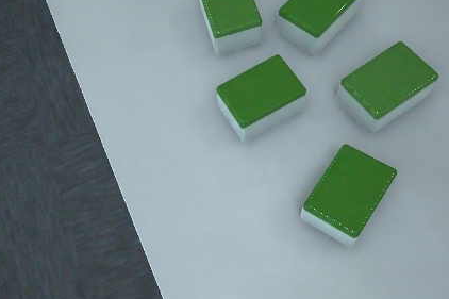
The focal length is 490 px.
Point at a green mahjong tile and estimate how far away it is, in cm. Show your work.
Pixel: (351, 199)
Edge pixels: (323, 231), (370, 156)
Size in the image = √((370 - 323)² + (231 - 156)²) = 89 px
Real size ≈ 5.6 cm
Depth = focal length · real size / size in the image = 490 · 5.6 / 89 = 30.8 cm
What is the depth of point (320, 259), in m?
0.316
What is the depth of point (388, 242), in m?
0.313
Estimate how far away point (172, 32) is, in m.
0.400
